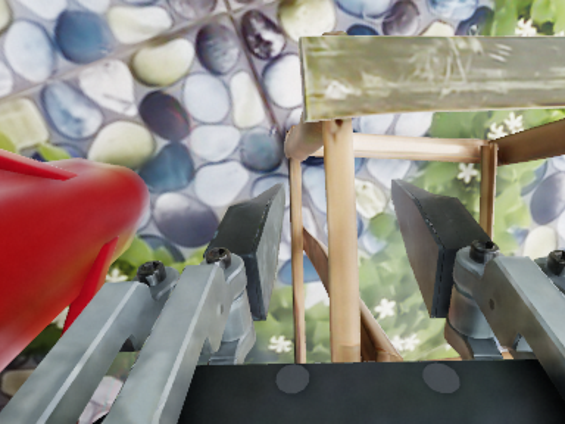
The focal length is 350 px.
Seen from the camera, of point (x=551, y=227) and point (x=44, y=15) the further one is point (x=551, y=227).
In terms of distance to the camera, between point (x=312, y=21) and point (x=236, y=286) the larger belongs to point (x=312, y=21).
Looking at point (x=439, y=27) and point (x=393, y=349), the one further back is point (x=439, y=27).
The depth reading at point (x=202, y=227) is 13.4 inches.
